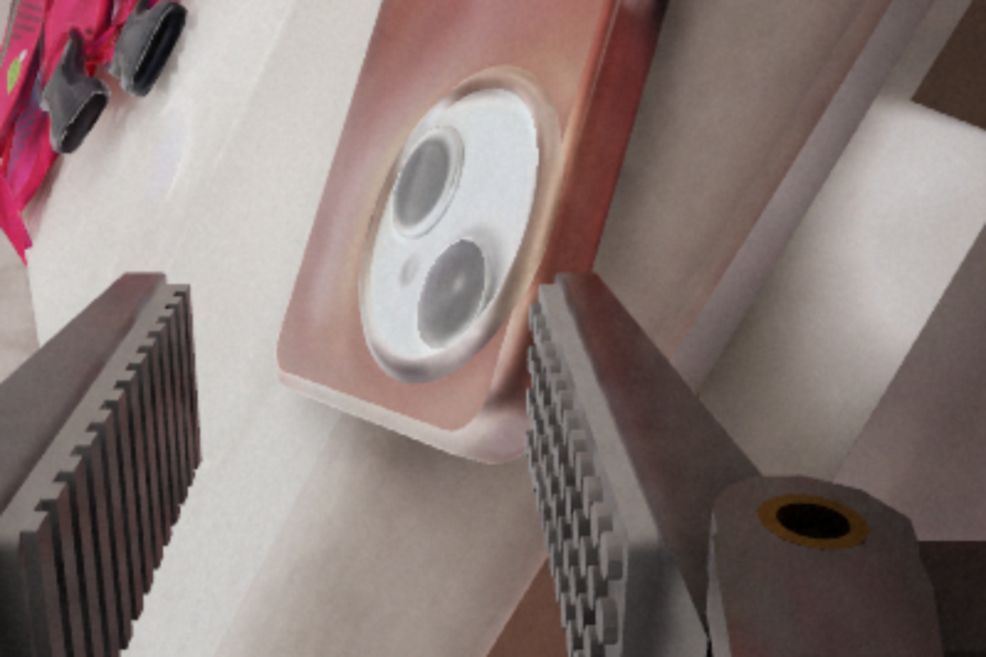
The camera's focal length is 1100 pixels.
What's the lateral misalignment of pixel (85, 38) relative to the jaws in inches? Return JSON. Positive means right.
=> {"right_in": -4.9}
Along the direction of approach, how far does pixel (85, 38) lie ahead of the tips in inches? Return JSON.
=> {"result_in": 13.1}
Compute the x-y correction (gripper frame, no approach) needed to point the gripper at pixel (312, 379). (in inches) Return JSON. Count right and up as positive.
=> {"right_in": -0.5, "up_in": -1.2}
Please find the distance between pixel (643, 75) and the gripper's fingertips. (in inches) Return JSON.
=> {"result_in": 2.6}
how much further does the gripper need to advance to be level with pixel (312, 379)
(in inches) Return JSON.
=> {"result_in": 2.7}
